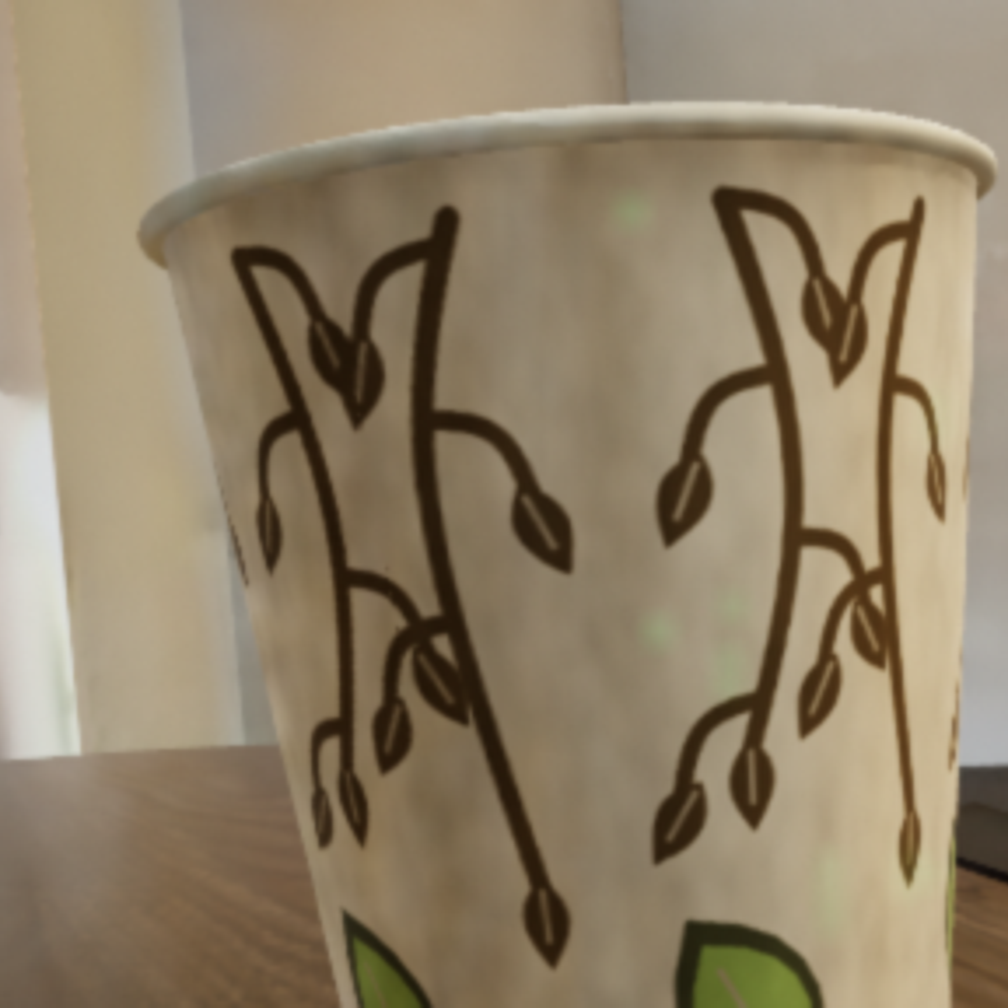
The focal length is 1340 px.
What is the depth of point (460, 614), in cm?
10.9
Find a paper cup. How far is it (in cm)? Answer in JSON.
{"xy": [530, 537], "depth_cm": 10.7}
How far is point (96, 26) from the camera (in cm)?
151.9
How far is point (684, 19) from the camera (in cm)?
157.4
